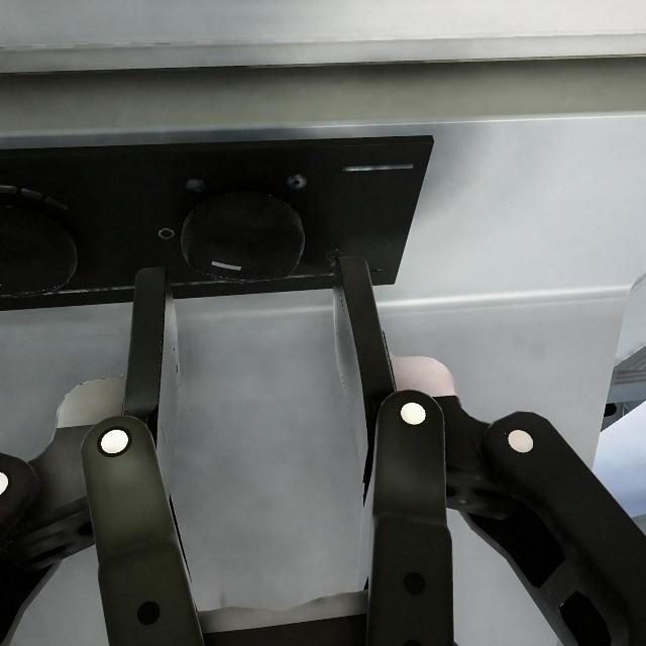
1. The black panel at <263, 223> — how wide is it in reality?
The estimated width of the black panel at <263, 223> is 27 mm.
